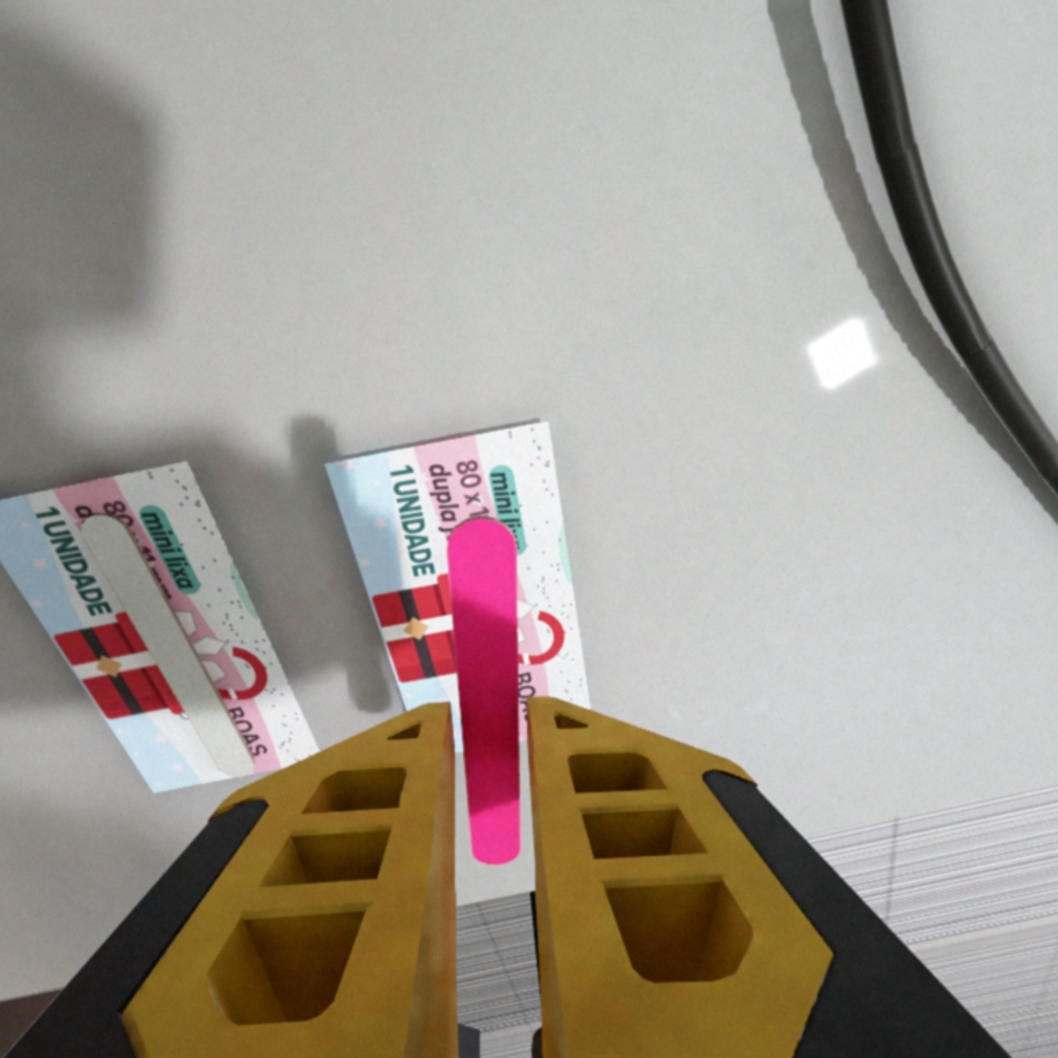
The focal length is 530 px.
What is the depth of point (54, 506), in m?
0.117
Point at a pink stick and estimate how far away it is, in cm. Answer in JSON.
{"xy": [472, 574], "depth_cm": 7.8}
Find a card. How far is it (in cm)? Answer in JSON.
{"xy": [255, 672], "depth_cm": 13.8}
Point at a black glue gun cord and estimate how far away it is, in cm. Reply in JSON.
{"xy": [923, 238], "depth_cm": 9.8}
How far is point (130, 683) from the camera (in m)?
0.137
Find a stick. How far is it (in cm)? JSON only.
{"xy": [138, 576], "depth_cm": 12.3}
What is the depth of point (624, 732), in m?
0.076
